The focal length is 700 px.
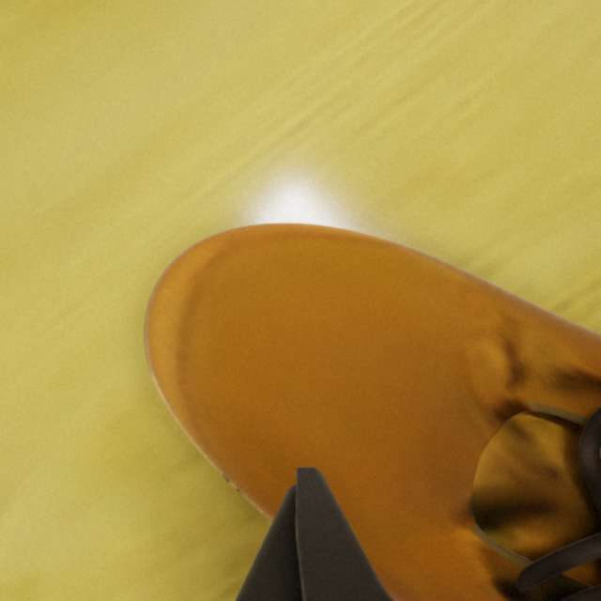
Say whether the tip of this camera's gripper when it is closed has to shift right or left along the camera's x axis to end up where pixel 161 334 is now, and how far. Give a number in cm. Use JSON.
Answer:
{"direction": "left", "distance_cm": 3.8}

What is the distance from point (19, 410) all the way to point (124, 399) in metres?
0.03

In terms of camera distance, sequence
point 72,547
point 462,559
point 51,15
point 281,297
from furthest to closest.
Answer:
point 51,15, point 72,547, point 281,297, point 462,559

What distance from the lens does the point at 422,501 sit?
16.7 centimetres

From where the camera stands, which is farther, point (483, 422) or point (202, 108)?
point (202, 108)

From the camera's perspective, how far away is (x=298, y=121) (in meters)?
0.24

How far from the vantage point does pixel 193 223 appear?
0.23 m

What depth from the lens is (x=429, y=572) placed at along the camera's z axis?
168mm

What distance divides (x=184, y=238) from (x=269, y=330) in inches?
2.60

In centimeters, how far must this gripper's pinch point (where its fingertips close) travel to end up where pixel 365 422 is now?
7.1

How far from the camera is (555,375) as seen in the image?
0.532 ft

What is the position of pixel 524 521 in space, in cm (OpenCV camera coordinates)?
(5.2, 5.1, 16.2)

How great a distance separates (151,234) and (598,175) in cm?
15.0

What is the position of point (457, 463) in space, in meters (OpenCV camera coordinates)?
(0.037, 0.038, 0.166)

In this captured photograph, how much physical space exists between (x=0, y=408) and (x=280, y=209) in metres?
0.11

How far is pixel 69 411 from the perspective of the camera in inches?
8.93

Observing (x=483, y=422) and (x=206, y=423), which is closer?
(x=483, y=422)

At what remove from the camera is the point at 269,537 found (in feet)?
0.27

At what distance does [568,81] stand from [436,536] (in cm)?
15.9

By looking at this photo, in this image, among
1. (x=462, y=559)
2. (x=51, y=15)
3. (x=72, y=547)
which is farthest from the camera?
(x=51, y=15)

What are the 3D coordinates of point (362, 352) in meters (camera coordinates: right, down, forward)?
(0.016, 0.013, 0.176)

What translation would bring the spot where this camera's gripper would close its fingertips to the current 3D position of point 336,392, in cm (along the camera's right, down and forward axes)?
(0.8, -0.7, 7.2)

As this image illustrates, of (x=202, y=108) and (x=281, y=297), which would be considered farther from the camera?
(x=202, y=108)

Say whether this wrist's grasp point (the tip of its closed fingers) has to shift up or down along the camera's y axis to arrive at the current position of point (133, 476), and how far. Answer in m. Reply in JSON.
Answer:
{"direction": "down", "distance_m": 0.026}

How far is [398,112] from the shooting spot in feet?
0.78

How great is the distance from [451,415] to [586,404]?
0.03m

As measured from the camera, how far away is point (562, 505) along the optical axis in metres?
0.16
